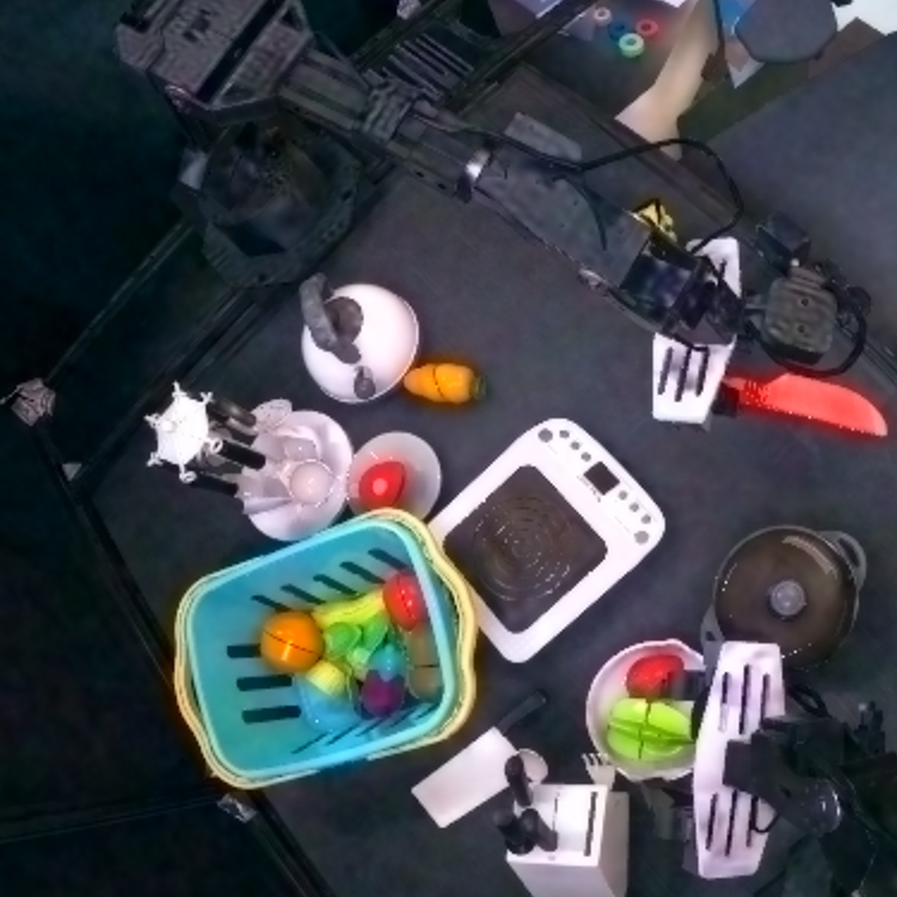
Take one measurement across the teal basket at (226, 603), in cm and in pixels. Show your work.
Physical size ≈ 18.3 cm
Edges: (290, 545), (361, 758)
Size in the image = √((361 − 290)² + (758 − 545)²) = 225 px
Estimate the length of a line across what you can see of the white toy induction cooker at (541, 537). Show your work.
Physical size ≈ 15.2 cm
Edges: (483, 473), (597, 599)
Size in the image = √((597 − 483)² + (599 − 473)²) = 170 px
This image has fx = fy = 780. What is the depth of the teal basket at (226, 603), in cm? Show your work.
Depth = focal length × physical size ÷ size in the image = 780 × 18.3 ÷ 225 = 63.4 cm
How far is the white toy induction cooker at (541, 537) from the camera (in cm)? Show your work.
Depth = focal length × physical size ÷ size in the image = 780 × 15.2 ÷ 170 = 69.7 cm
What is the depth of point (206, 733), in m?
0.637
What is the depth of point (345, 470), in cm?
76.9
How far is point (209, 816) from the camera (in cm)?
68.5
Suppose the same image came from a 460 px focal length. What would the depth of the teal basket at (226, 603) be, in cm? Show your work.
Depth = focal length × physical size ÷ size in the image = 460 × 18.3 ÷ 225 = 37.4 cm
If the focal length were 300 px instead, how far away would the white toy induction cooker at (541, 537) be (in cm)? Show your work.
Depth = focal length × physical size ÷ size in the image = 300 × 15.2 ÷ 170 = 26.8 cm
